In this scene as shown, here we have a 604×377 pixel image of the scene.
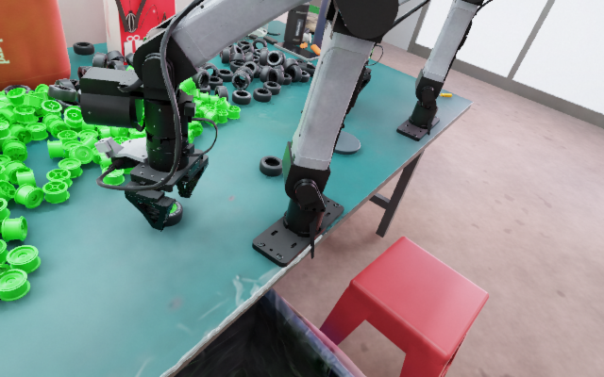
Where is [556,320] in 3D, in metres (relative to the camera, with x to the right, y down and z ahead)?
(1.047, 0.546, 1.606)

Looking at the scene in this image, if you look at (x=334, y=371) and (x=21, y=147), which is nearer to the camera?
(x=21, y=147)

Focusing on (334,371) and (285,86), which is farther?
(285,86)

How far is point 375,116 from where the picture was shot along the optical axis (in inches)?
44.72

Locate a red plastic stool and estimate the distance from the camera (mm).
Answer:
(425, 302), 931 mm

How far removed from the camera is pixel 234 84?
108.0 cm

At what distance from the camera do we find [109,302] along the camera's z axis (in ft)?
1.652

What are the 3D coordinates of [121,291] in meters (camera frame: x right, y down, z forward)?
(-0.241, 0.138, 0.519)

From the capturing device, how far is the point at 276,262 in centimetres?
60.7

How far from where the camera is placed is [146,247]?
0.586 m

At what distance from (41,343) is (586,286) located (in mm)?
2142

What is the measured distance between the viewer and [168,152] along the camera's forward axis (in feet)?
1.761

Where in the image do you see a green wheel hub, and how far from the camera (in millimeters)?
(24,255), 513 millimeters

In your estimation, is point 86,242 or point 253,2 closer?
point 253,2

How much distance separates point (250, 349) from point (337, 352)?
26.3cm

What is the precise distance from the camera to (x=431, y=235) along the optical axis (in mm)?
1890

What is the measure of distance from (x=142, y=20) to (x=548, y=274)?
196.8 centimetres

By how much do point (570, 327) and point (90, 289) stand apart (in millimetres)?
1802

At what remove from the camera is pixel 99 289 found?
51.5 centimetres
